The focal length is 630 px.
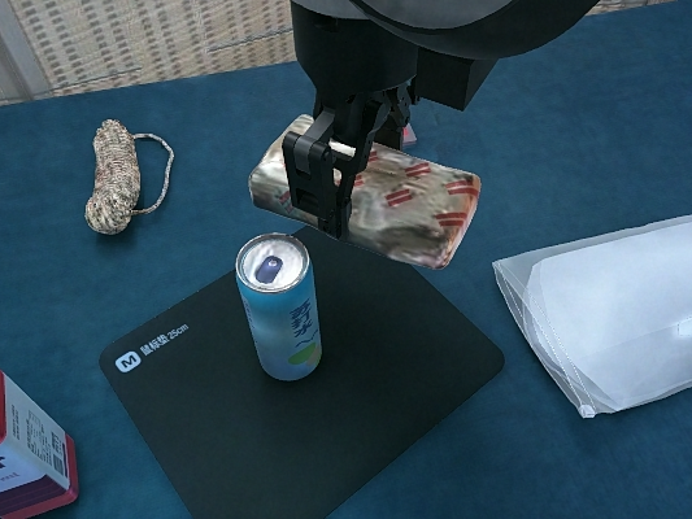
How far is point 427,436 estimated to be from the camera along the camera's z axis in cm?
52.7

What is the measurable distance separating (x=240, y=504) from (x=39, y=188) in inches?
16.82

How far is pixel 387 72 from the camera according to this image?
12.65 inches

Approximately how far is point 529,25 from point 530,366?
0.450 m

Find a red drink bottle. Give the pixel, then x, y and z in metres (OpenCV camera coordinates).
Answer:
(8, 475), at (-0.227, 0.146, 0.429)

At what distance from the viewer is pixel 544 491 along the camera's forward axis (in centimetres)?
49.8

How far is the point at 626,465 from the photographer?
50.9 cm

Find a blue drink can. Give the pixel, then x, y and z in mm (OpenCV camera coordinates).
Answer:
(271, 308), at (-53, 35, 453)

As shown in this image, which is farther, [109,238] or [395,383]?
[109,238]

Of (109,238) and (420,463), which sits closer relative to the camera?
(420,463)

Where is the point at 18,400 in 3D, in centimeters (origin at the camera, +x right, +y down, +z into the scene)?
(-22.4, 9.6, 43.6)

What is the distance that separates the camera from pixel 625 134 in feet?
2.421

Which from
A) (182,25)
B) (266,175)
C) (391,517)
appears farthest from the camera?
(182,25)

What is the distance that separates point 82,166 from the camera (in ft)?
2.374

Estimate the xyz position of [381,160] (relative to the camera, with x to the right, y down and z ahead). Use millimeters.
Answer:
(24, -68, 431)

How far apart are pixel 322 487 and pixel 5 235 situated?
0.428 meters

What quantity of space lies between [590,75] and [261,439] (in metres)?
0.612

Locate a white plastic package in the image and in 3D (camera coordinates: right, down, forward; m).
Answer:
(593,295), at (0.217, 0.031, 0.545)

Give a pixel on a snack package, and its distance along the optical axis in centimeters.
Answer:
[421,217], 39.9 centimeters

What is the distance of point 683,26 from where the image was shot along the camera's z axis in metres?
0.862

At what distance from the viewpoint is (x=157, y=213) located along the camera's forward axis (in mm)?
680
